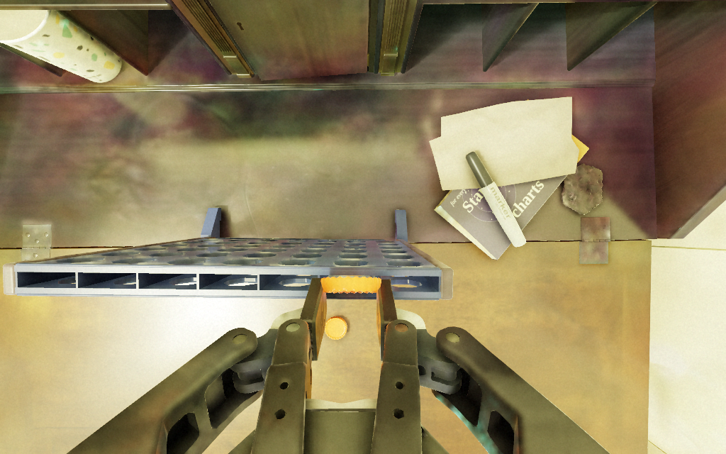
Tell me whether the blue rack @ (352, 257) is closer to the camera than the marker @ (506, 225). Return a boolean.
true
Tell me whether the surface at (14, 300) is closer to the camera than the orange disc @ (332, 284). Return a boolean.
false
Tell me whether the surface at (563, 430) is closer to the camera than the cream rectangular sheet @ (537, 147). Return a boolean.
true
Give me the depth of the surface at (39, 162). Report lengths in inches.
It's 16.4 in away.
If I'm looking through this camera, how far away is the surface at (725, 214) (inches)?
The depth is 28.0 in.
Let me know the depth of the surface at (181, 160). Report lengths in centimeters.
Around 41.7 cm.
